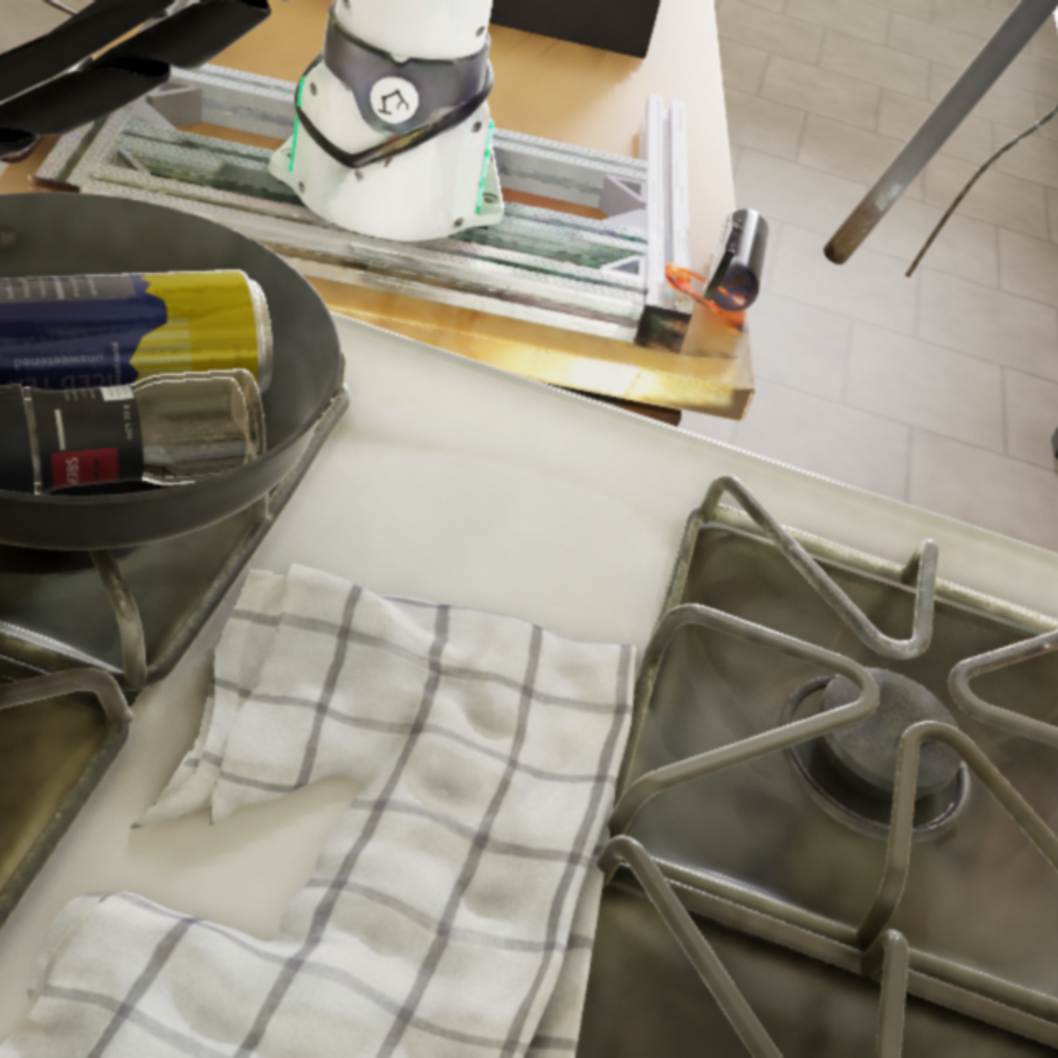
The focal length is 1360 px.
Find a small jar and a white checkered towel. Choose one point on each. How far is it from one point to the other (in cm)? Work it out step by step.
Small jar: pixel (126, 419), depth ≈ 51.3 cm
White checkered towel: pixel (442, 814), depth ≈ 49.7 cm
Offset in the image plane ≈ 18.9 cm
Depth offset = 51.3 − 49.7 = 1.6 cm
Total distance = √(offset in the image plane² + depth offset²) = √(18.9² + 1.6²) = 19.0 cm
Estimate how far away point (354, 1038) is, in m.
0.427
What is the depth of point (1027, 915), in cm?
55.2
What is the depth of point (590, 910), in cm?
47.5
